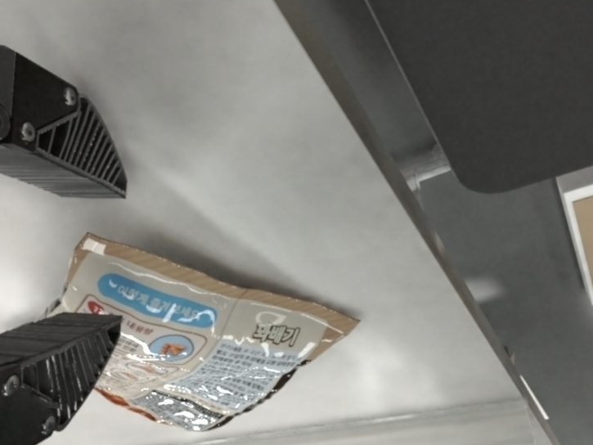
Work out how far the snack bag @ (230, 343) is from the camera's viewpoint. I need it in inches. Round it.

10in

Need depth of the surface at (168, 86) from the camera. I need it in inches. Round it.

7in

What is the depth value of the surface at (376, 127) (inches)? Round it.

43in

